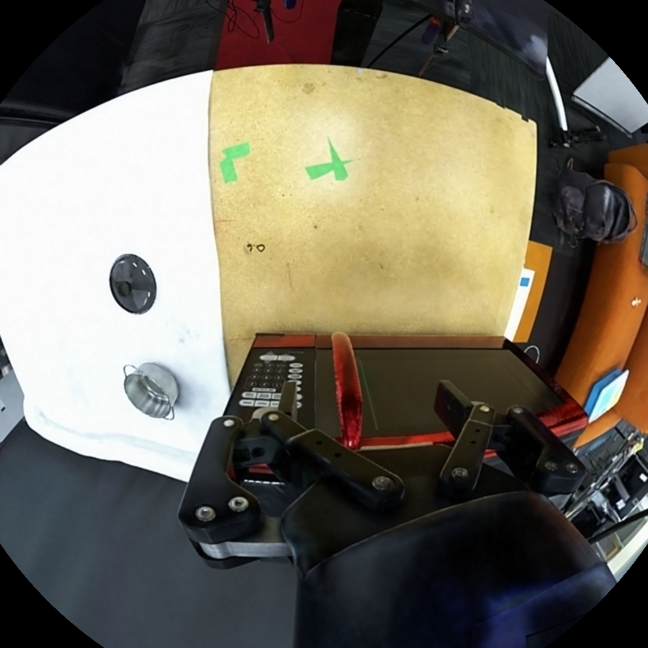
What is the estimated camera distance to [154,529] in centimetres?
44.7

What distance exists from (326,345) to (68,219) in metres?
0.608

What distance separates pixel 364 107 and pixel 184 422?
0.752m

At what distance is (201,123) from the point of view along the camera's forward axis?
315 mm

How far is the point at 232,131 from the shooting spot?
1.088 ft

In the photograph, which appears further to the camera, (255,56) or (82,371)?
(255,56)

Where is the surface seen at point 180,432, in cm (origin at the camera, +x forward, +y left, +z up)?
(59.0, 37.2, -28.0)

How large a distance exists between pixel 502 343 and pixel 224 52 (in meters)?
1.503

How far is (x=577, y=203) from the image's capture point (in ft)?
2.730

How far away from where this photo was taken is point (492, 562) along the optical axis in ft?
0.077

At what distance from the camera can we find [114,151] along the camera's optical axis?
31.8 centimetres

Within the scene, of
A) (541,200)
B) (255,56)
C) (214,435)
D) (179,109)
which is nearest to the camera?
(214,435)

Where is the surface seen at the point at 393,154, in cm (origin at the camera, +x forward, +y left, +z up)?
(35.3, -10.9, 26.5)

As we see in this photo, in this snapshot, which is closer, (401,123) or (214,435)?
(214,435)

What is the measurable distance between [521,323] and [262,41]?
197.9cm

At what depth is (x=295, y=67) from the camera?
28.7 cm

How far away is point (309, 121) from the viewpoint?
0.331m

